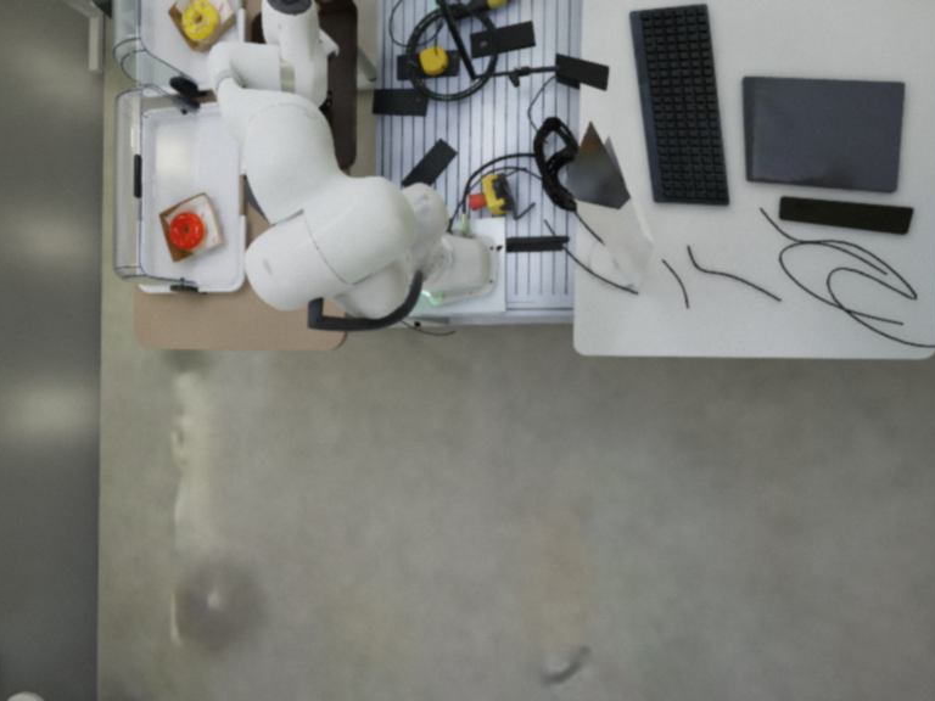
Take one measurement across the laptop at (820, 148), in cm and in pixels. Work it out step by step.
Actual size ≈ 21.7 cm
Opposite edges: (819, 187), (823, 79)
Apparent size = √((823 − 819)² + (187 − 79)²) = 108 px
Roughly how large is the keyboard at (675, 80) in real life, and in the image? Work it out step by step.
Actual size ≈ 42.5 cm
Opposite edges: (667, 7), (690, 204)
Apparent size = √((690 − 667)² + (204 − 7)²) = 198 px
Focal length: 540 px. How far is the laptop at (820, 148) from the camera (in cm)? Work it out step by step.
Distance from the camera = focal length × actual size / apparent size = 540 × 21.7 / 108 = 108.5 cm
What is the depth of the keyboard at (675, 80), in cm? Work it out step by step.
Distance from the camera = focal length × actual size / apparent size = 540 × 42.5 / 198 = 115.9 cm
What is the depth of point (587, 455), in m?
2.001
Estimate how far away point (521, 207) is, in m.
1.291
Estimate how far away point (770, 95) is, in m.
1.108
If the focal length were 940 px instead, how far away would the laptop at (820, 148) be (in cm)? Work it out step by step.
Distance from the camera = focal length × actual size / apparent size = 940 × 21.7 / 108 = 188.9 cm
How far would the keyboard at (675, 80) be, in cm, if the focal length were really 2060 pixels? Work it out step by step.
Distance from the camera = focal length × actual size / apparent size = 2060 × 42.5 / 198 = 442.2 cm
